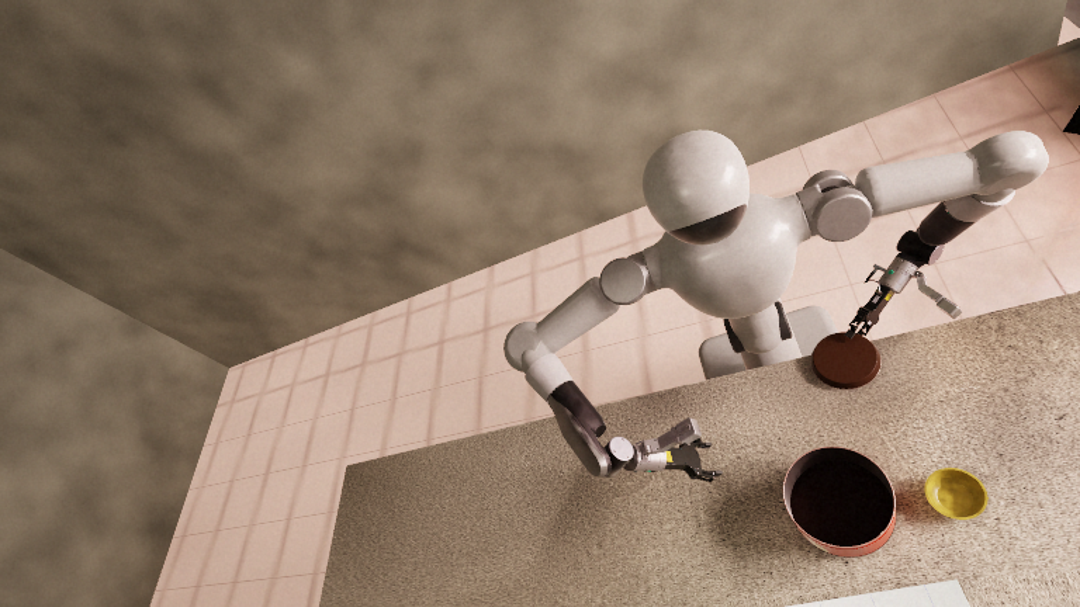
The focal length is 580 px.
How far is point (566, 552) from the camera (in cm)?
152.1
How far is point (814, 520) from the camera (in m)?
1.288
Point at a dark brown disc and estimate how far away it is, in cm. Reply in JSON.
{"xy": [864, 363], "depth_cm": 140.0}
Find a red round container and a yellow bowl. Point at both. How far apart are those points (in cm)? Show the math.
Red round container: pixel (836, 520), depth ≈ 126.9 cm
Yellow bowl: pixel (958, 495), depth ≈ 119.1 cm
Gap in the image plane ≈ 22.7 cm
Depth gap = 126.9 − 119.1 = 7.8 cm
Straight-line distance = √(gap in the image plane² + depth gap²) = √(22.7² + 7.8²) = 24.0 cm
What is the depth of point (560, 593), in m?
1.471
